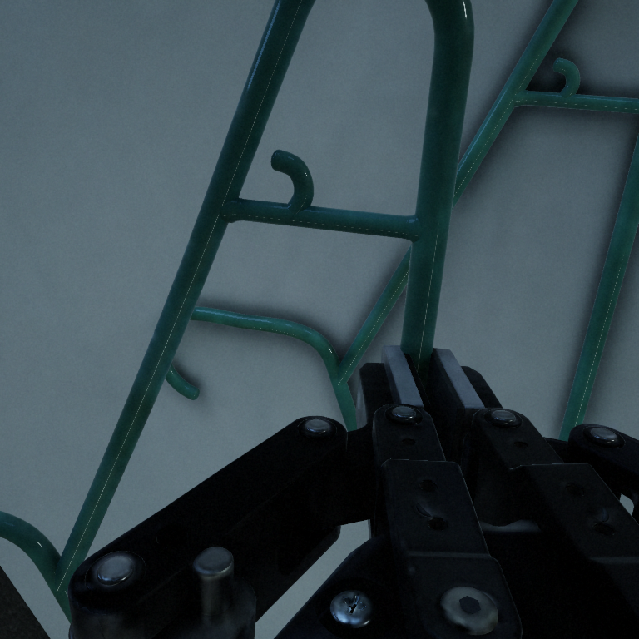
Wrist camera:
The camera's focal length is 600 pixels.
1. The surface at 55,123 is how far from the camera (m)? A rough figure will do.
Around 0.32 m.
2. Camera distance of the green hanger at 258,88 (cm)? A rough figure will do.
Approximately 14 cm.
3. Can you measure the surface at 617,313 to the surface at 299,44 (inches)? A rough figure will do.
That's roughly 7 in.
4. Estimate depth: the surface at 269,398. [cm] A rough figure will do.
Its depth is about 34 cm.
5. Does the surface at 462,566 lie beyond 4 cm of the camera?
yes
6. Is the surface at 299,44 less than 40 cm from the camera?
yes
